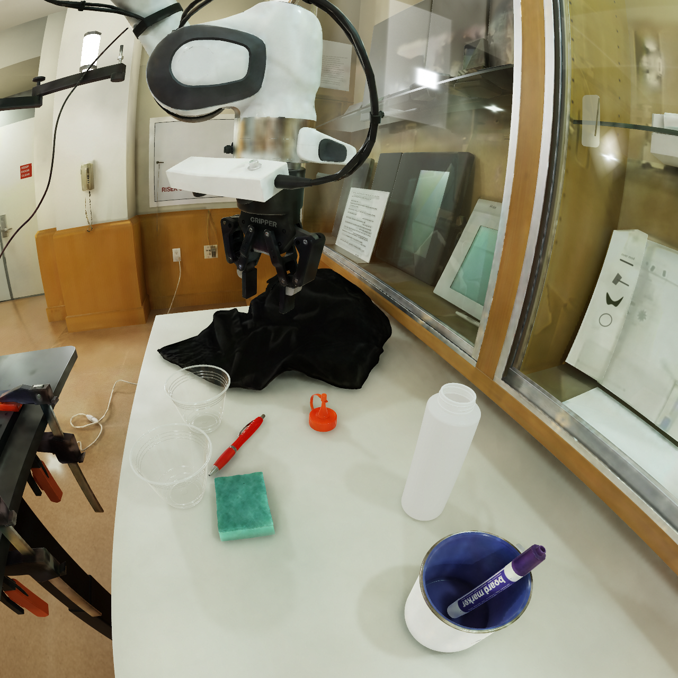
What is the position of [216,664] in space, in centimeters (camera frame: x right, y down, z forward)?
(-10.5, 27.9, 19.2)

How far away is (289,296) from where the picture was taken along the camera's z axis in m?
0.413

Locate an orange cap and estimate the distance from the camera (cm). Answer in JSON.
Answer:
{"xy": [326, 419], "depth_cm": 49.5}

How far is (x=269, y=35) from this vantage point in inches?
9.14

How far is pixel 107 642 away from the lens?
589 millimetres

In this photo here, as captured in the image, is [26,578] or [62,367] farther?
[26,578]

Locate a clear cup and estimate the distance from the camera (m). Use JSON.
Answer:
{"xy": [162, 452], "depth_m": 0.367}

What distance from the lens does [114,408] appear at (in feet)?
5.263

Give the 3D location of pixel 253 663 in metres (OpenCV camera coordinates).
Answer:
(-0.073, 0.277, 0.200)

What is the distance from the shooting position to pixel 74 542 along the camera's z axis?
34.26 inches

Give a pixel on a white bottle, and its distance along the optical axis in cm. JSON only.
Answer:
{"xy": [456, 419], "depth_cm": 29.2}

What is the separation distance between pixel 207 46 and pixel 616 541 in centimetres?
69.9

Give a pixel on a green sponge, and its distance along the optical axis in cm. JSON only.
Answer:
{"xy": [234, 505], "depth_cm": 34.0}

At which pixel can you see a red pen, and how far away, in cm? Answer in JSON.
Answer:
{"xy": [224, 456], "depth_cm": 41.4}

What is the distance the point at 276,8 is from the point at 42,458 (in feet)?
6.186

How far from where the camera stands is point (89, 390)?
1708 mm

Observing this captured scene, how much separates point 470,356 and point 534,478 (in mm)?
209

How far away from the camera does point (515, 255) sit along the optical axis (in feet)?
1.271

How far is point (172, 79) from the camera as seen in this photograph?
0.715 feet

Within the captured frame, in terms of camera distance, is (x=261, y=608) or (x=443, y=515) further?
(x=443, y=515)

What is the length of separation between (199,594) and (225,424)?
0.266 meters

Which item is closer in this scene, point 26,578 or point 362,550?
point 362,550
